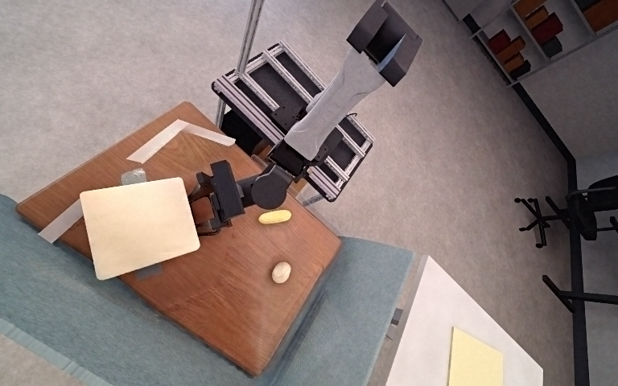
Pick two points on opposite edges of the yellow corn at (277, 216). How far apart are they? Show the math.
Real size ≈ 8.7 cm
Edge pixels: (259, 219), (291, 214)
Size in the image = √((291 − 259)² + (219 − 214)²) = 32 px
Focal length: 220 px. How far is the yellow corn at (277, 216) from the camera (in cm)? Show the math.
Distance = focal length × real size / size in the image = 220 × 8.7 / 32 = 59.8 cm
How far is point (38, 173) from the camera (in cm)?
90.8
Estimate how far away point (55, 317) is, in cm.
23.7
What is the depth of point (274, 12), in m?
1.73
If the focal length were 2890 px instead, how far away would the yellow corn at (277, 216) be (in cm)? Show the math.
Distance = focal length × real size / size in the image = 2890 × 8.7 / 32 = 785.7 cm
